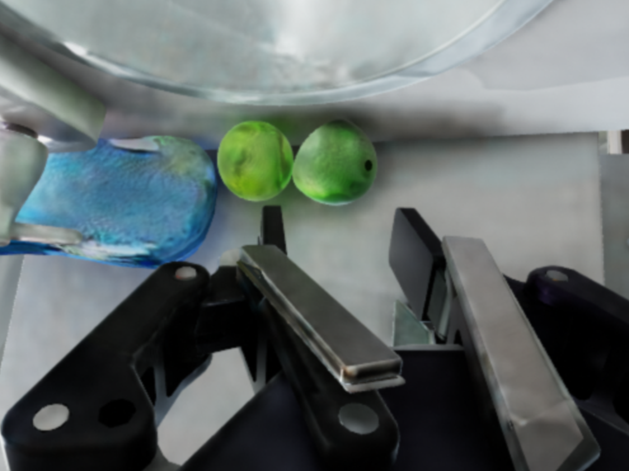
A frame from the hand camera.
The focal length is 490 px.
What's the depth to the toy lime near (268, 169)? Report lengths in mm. 193 millimeters
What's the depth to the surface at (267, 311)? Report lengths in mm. 98 millimeters
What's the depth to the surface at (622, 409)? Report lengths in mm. 116 millimeters
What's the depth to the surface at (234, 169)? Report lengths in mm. 193 millimeters
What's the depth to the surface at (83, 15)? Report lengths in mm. 153 millimeters
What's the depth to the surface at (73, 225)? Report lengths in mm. 207 millimeters
